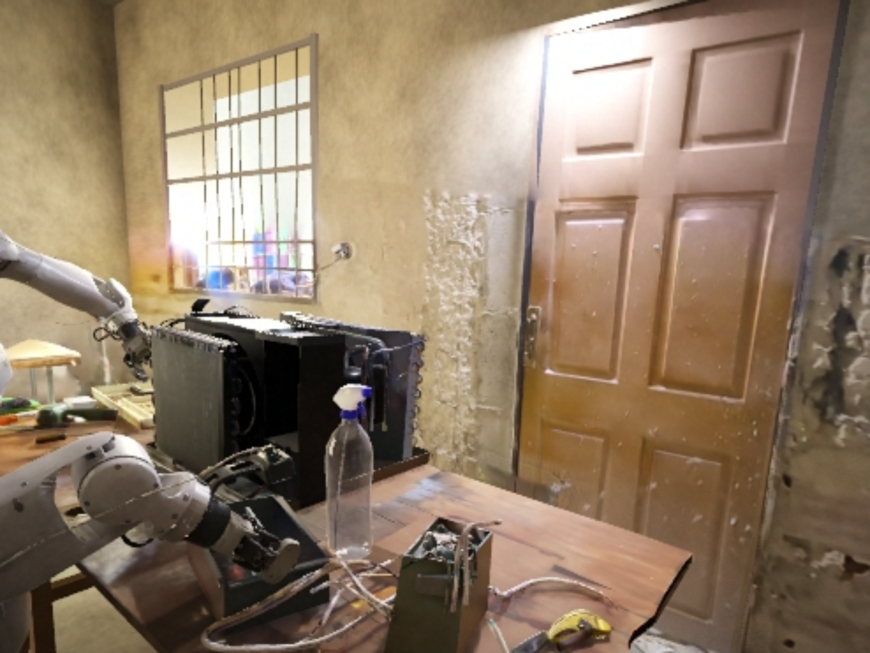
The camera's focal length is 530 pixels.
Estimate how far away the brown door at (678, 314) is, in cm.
172.6
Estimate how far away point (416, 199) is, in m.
2.286
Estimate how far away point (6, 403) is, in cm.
161.6
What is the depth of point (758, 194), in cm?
156.4
